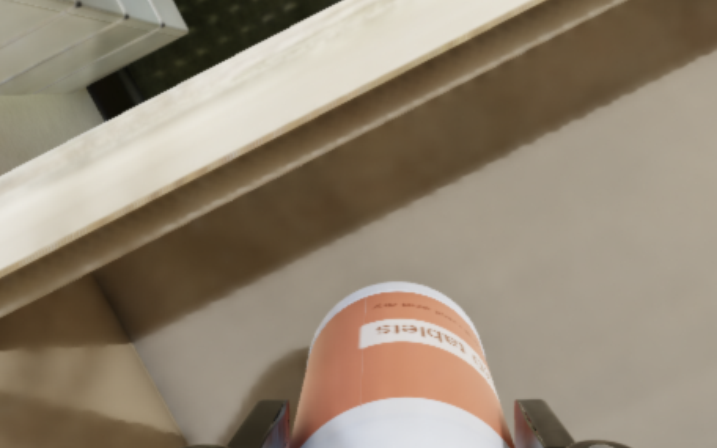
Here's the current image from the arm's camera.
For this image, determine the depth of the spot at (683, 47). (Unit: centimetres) 24.9cm.
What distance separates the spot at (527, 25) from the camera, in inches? 6.5in.
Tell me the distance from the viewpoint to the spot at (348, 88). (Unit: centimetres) 14.7cm.
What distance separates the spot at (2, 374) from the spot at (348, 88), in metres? 0.128m.
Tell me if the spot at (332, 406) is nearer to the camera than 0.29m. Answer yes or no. Yes.
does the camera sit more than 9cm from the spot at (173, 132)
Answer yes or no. Yes.
